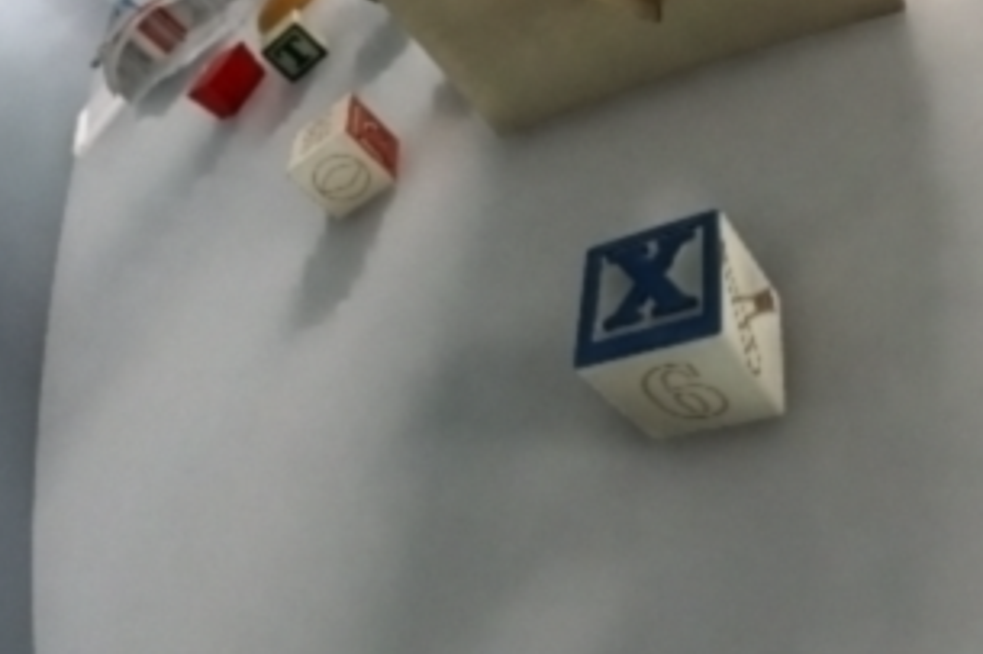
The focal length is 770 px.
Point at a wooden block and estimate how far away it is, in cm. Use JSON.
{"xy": [700, 346], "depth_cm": 12.7}
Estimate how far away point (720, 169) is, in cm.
18.5
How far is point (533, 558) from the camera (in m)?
0.163
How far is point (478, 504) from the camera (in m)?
0.180
